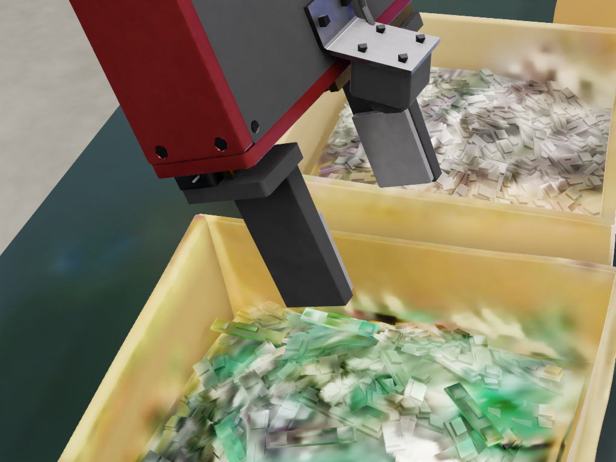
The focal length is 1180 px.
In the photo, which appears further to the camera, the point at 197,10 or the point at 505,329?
the point at 505,329

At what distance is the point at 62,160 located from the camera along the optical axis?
216.1 centimetres

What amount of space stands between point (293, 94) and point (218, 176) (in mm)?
39

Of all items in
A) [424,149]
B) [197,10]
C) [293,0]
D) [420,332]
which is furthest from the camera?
[420,332]

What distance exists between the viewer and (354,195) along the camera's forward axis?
0.665 m

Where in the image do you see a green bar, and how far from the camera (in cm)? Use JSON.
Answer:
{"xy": [490, 439], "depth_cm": 53.0}

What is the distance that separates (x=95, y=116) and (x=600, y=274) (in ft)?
5.919

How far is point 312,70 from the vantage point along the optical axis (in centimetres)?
42.7

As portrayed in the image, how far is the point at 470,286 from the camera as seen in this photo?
60.5cm

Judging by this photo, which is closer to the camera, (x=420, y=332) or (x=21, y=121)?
(x=420, y=332)

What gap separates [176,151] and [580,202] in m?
0.358

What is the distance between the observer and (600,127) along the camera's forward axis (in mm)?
775

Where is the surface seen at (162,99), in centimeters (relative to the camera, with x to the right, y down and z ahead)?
(-4.9, -4.4, 39.7)

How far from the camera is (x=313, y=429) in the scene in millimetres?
522

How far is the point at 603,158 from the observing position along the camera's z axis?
0.740m

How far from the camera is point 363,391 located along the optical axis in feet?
1.786

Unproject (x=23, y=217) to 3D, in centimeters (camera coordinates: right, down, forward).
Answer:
(-48.6, -2.3, 202.6)

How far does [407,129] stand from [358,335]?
133 millimetres
